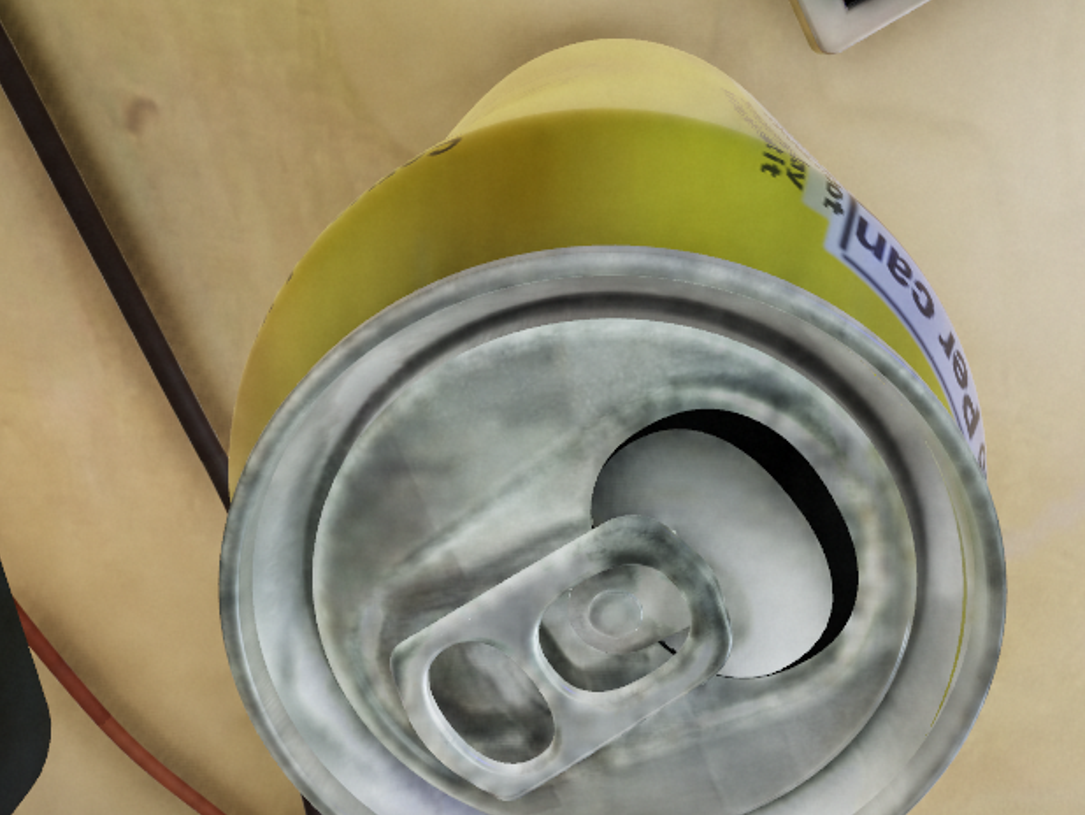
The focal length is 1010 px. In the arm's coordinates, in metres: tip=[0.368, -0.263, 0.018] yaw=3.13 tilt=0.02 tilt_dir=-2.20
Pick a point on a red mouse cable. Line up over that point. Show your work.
Red mouse cable: at (174, 782)
Where the gripper would land: (632, 363)
Error right in the image ~ -0.104 m
Error up in the image ~ -0.119 m
Image right, in the arm's axes = (cos(yaw), sin(yaw)) = (cos(3.13), sin(3.13)) = (-1.000, 0.012)
Image up, in the arm's axes = (-sin(yaw), cos(yaw)) = (-0.012, -1.000)
Move = error right * image right + error up * image up = -0.104 * (-1.000, 0.012) + (-0.119) * (-0.012, -1.000) = (0.105, 0.118) m
Target = tip + move = (0.368, -0.263) + (0.105, 0.118) = (0.473, -0.145) m
Distance to move = sqrt(0.105**2 + 0.118**2) = 0.158 m
Lined up before moving (within 0.02 m)? 0.158 >= 0.02, so no
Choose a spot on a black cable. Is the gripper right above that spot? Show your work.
Black cable: at (78, 211)
Where the gripper would land: (632, 363)
Error right in the image ~ -0.095 m
Error up in the image ~ 0.008 m
Image right, in the arm's axes = (cos(yaw), sin(yaw)) = (cos(3.13), sin(3.13)) = (-1.000, 0.012)
Image up, in the arm's axes = (-sin(yaw), cos(yaw)) = (-0.012, -1.000)
Move = error right * image right + error up * image up = -0.095 * (-1.000, 0.012) + 0.008 * (-0.012, -1.000) = (0.095, -0.009) m
Target = tip + move = (0.368, -0.263) + (0.095, -0.009) = (0.463, -0.272) m
Distance to move = sqrt(0.095**2 + (-0.009)**2) = 0.095 m
Lined up (within 0.02 m)? 0.095 >= 0.02, so no
